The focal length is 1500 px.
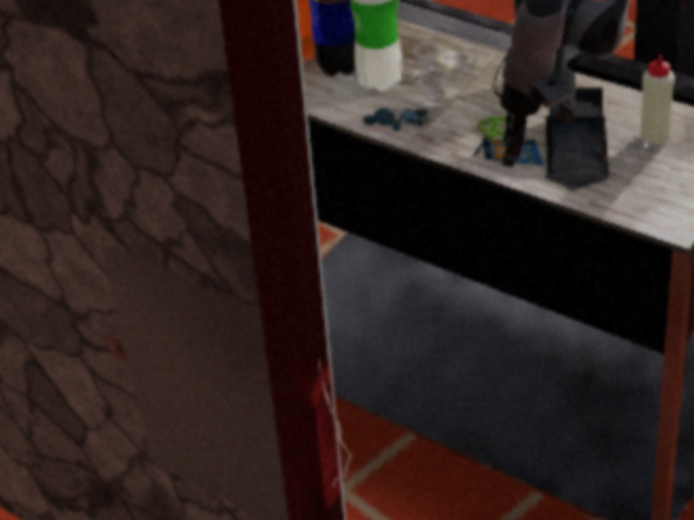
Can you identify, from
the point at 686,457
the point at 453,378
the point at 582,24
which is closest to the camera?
the point at 582,24

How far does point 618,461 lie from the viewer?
3.471 m

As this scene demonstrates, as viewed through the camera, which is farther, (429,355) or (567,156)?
(429,355)

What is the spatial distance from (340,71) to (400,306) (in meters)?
0.950

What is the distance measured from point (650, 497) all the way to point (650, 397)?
29.5cm

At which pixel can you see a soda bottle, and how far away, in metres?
[376,9], 2.934 metres

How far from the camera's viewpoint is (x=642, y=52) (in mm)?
3574

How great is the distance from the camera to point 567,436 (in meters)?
3.535

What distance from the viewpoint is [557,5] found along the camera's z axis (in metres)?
2.633

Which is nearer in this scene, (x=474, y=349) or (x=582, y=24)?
(x=582, y=24)

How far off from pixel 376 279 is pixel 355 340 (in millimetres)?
230

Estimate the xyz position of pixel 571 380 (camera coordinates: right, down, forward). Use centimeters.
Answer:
(53.4, 28.6, 366.0)

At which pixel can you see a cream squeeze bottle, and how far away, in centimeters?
(654, 132), 287.1 centimeters

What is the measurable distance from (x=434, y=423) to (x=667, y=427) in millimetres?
691

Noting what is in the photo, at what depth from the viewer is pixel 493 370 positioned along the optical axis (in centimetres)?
370.2

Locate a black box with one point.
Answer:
(571, 160)

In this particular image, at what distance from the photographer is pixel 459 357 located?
3.741 meters

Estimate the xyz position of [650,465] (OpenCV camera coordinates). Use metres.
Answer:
(0.675, 0.457, 3.456)

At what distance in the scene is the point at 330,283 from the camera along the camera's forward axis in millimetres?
3971

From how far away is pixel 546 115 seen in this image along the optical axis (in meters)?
2.867
